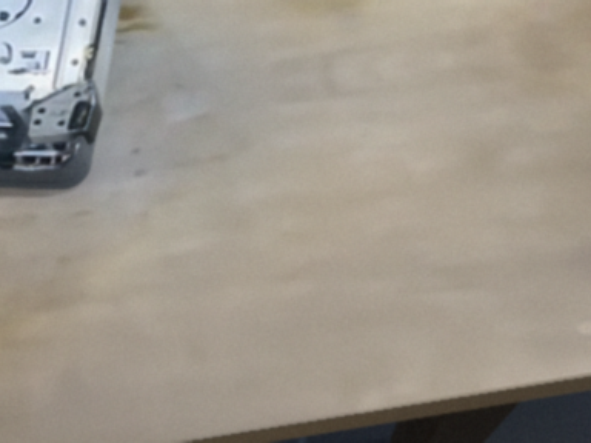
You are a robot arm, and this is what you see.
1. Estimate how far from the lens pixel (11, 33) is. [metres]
0.352
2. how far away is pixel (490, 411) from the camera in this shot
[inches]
25.3
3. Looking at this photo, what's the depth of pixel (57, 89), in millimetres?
334
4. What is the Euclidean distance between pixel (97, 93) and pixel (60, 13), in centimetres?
4.3
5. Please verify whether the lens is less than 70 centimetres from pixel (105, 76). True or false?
true
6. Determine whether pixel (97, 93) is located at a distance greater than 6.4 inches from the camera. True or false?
true
